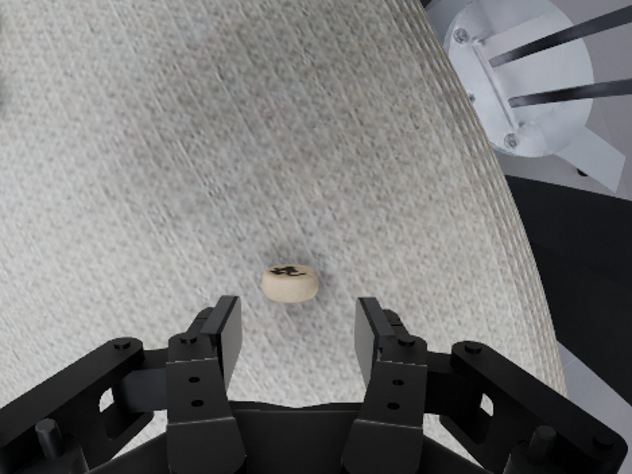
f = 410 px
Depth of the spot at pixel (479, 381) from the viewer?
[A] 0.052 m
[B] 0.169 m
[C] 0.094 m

[C]

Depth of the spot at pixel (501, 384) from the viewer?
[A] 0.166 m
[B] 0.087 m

[B]

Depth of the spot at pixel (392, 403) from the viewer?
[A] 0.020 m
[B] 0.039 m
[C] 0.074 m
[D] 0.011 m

[C]

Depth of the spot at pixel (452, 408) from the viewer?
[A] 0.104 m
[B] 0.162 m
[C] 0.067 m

[A]

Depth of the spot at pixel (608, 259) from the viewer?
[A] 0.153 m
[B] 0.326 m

[B]

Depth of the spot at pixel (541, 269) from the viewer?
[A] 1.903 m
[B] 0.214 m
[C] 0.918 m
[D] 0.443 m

[D]

